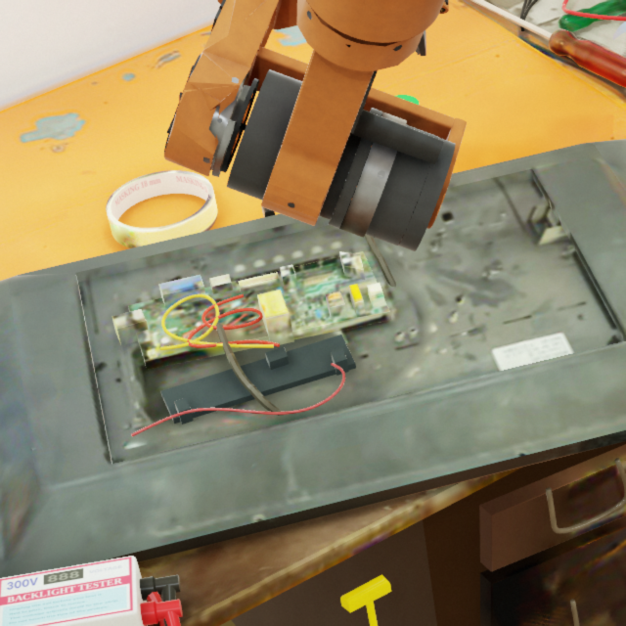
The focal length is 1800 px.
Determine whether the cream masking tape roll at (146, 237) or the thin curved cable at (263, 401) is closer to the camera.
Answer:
the thin curved cable
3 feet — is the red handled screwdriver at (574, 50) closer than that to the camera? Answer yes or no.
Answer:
no
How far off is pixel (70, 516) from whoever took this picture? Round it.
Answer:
4 feet
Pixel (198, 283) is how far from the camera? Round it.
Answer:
4 feet
